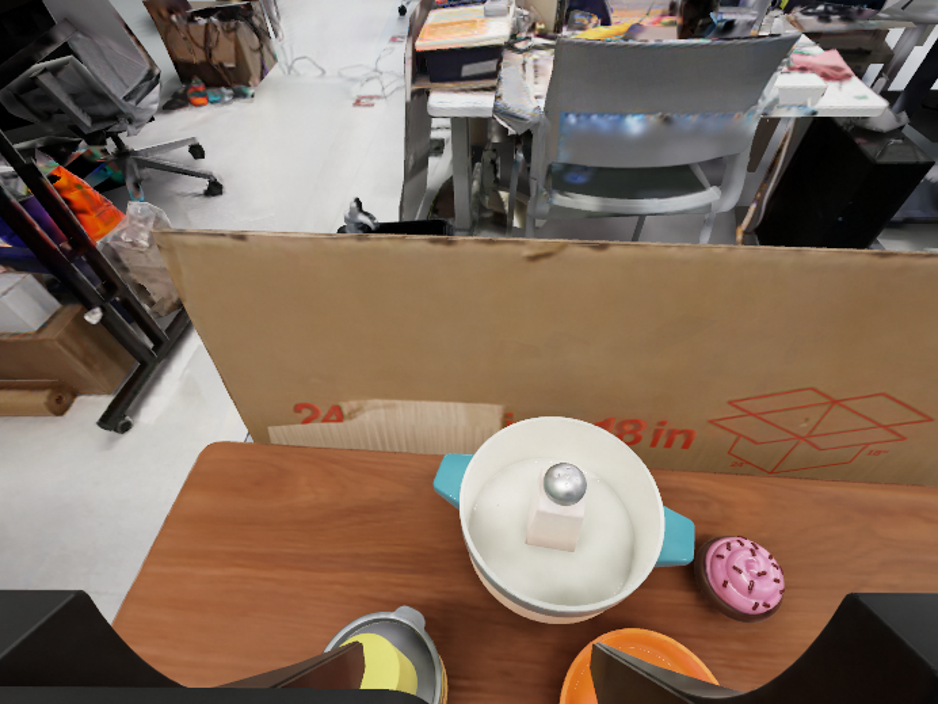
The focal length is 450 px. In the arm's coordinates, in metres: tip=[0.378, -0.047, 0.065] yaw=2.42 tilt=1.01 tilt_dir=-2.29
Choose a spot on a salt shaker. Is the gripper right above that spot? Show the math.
Salt shaker: at (560, 510)
Going straight down, the gripper lands at: (481, 688)
Gap right in the picture ≈ 0.048 m
Gap up in the picture ≈ 0.086 m
Picture right, in the arm's axes = (cos(yaw), sin(yaw)) = (cos(2.42), sin(2.42)) = (-0.751, 0.661)
Picture up, in the arm's axes = (-sin(yaw), cos(yaw)) = (-0.661, -0.751)
Move = gap right × picture right + gap up × picture up = 0.048 × (-0.751, 0.661) + 0.086 × (-0.661, -0.751) = (-0.093, -0.033) m
New position = tip + move = (0.378, -0.047) + (-0.093, -0.033) = (0.285, -0.080) m
Length of the move = √((-0.093)² + (-0.033)²) = 0.099 m
Lined up (within 0.02 m)? 0.099 ≥ 0.02, so no
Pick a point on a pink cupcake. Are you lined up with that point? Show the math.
Pink cupcake: at (719, 564)
Going straight down, the gripper lands at: (481, 688)
Gap right in the picture ≈ 0.144 m
Gap up in the picture ≈ 0.060 m
Picture right, in the arm's axes = (cos(yaw), sin(yaw)) = (cos(2.42), sin(2.42)) = (-0.751, 0.661)
Picture up, in the arm's axes = (-sin(yaw), cos(yaw)) = (-0.661, -0.751)
Move = gap right × picture right + gap up × picture up = 0.144 × (-0.751, 0.661) + 0.060 × (-0.661, -0.751) = (-0.148, 0.050) m
New position = tip + move = (0.378, -0.047) + (-0.148, 0.050) = (0.230, 0.003) m
Length of the move = √((-0.148)² + 0.050²) = 0.156 m
Lined up (within 0.02 m)? 0.156 ≥ 0.02, so no
